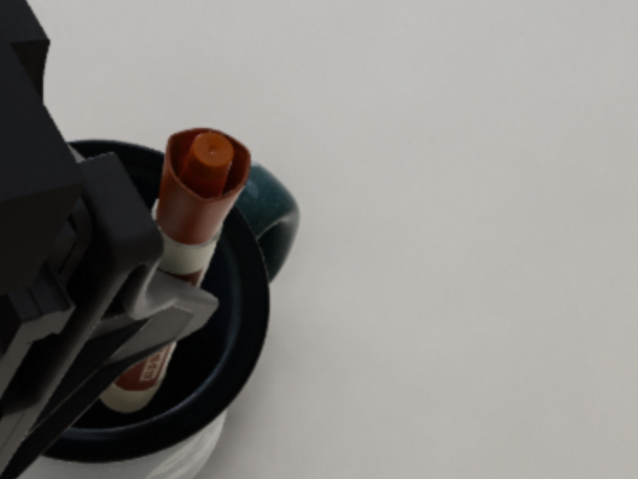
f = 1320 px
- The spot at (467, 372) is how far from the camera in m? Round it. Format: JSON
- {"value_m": 0.51}
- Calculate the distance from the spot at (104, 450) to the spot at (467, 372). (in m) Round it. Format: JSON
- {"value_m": 0.18}
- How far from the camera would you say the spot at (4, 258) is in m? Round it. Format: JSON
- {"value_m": 0.17}
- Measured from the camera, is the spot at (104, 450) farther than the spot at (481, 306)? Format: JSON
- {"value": false}
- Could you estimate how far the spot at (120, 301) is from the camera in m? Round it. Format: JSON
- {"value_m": 0.26}
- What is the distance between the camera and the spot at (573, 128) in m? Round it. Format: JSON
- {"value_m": 0.56}
